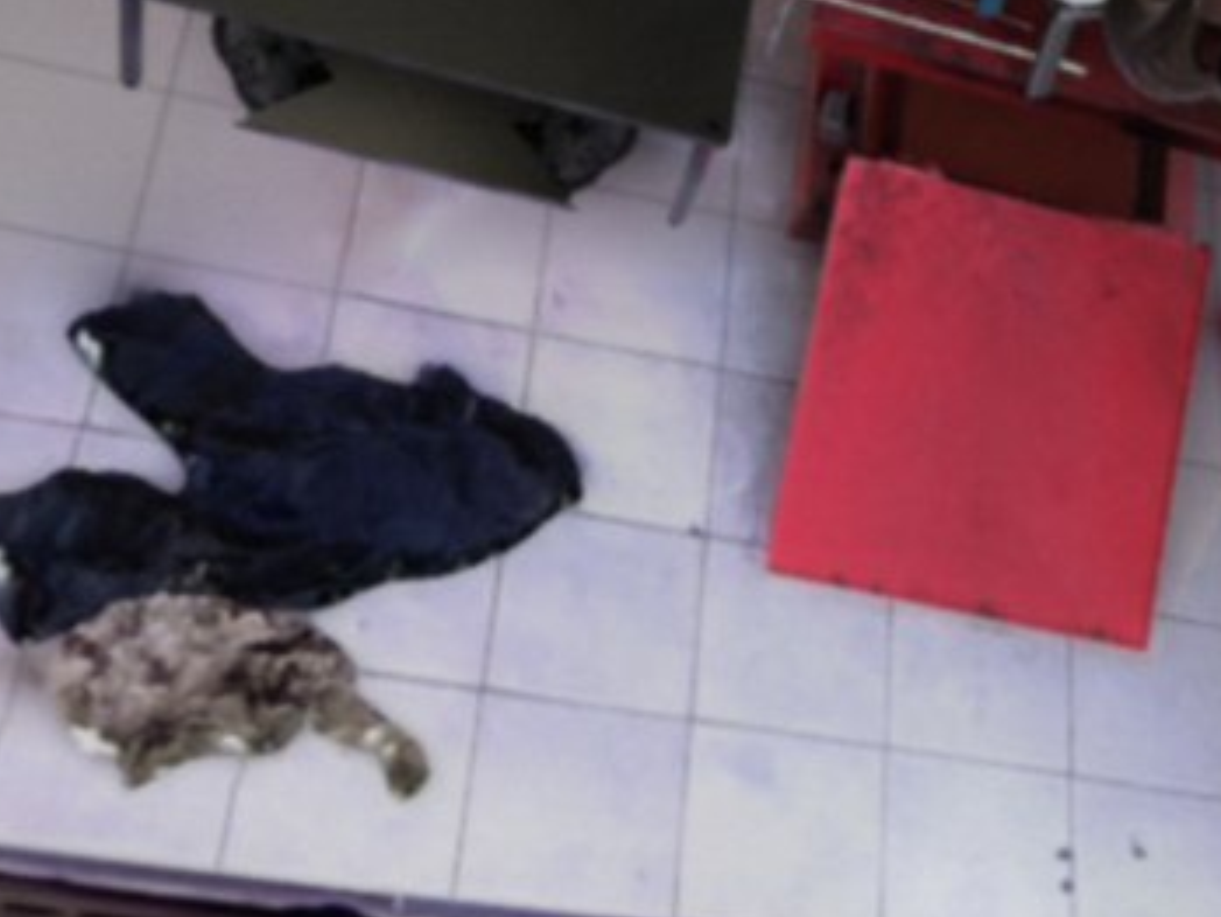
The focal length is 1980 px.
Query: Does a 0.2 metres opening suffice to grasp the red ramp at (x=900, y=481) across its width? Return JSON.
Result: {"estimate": false}
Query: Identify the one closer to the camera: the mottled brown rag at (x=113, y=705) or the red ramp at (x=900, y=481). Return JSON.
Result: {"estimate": "mottled brown rag"}
